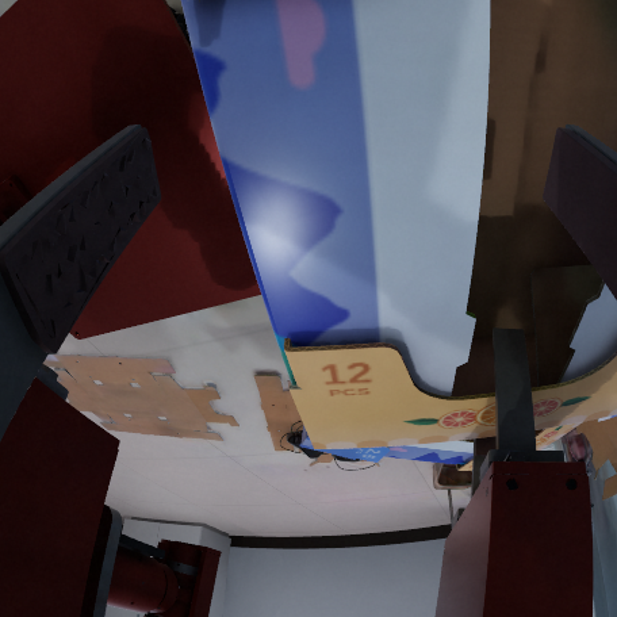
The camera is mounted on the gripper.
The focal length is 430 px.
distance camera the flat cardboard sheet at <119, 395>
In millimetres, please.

1556 millimetres

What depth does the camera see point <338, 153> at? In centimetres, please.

13.2 centimetres

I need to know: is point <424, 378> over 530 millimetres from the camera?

no

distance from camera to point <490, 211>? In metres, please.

0.242 metres

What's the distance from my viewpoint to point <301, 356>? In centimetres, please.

20.0 centimetres

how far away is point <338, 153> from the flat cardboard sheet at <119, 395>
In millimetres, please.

1662 millimetres

